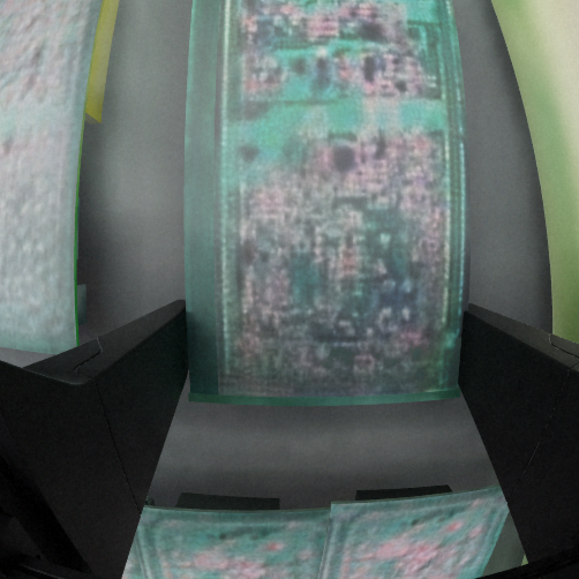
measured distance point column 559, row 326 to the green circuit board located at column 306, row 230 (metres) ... 0.09
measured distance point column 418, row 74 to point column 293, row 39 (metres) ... 0.03
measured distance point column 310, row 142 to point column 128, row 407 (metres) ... 0.07
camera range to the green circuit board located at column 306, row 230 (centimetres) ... 9
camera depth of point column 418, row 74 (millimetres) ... 86
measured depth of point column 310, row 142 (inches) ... 4
